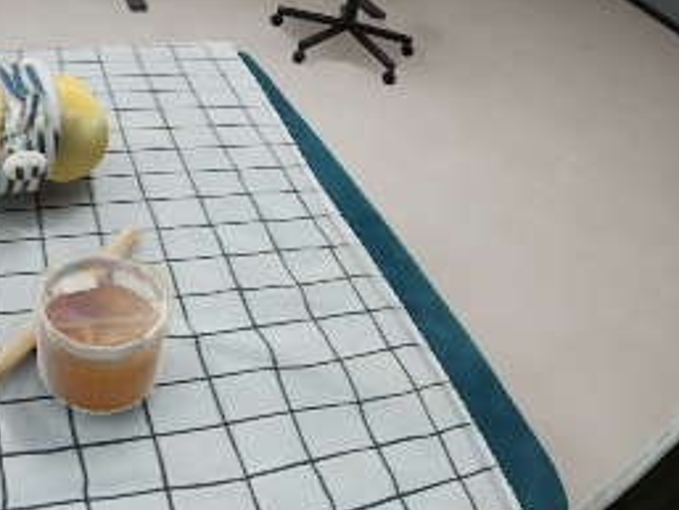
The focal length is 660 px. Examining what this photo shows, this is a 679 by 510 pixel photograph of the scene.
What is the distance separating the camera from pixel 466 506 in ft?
1.350

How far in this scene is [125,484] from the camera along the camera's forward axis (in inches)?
13.87

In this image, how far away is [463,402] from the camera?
47.9 centimetres

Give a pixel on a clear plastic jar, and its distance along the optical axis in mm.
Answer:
(77,376), 352 mm

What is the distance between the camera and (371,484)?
40.4 cm

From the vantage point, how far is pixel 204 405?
1.350ft

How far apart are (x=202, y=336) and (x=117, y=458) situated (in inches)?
4.55

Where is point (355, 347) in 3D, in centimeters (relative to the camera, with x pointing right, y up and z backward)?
(1.3, -6.8, -48.8)

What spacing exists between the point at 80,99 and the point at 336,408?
312 millimetres

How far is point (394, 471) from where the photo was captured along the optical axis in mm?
417

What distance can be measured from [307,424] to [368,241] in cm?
20.9

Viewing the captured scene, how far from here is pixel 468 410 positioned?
1.557 ft

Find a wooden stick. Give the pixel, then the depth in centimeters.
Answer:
(9, 360), 37.1 centimeters

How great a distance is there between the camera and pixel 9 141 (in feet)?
1.426

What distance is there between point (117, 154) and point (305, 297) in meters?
0.230

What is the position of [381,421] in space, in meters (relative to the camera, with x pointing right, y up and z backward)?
(0.032, -0.113, -0.444)
